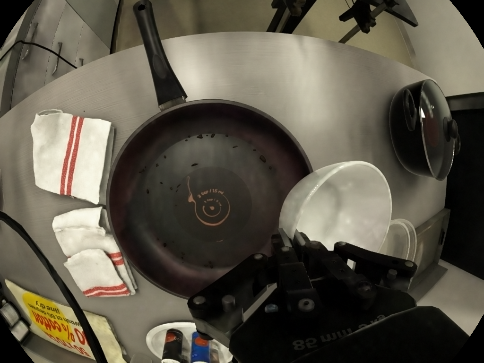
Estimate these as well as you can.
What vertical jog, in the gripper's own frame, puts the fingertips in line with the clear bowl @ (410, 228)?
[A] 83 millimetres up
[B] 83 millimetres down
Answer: B
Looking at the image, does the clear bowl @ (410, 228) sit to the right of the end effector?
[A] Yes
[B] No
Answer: A
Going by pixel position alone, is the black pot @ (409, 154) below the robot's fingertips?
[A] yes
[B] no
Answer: B
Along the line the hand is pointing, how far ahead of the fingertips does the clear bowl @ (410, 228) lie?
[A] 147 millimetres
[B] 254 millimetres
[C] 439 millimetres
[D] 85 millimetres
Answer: A
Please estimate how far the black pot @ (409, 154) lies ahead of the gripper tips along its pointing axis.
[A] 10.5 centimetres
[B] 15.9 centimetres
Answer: B
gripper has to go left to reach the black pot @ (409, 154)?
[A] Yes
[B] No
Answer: B
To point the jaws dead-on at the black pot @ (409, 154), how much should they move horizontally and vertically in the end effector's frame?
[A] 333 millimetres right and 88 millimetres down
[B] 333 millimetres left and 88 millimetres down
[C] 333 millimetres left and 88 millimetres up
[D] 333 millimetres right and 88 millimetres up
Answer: D
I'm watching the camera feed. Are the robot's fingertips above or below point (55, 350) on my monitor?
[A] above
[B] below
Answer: A
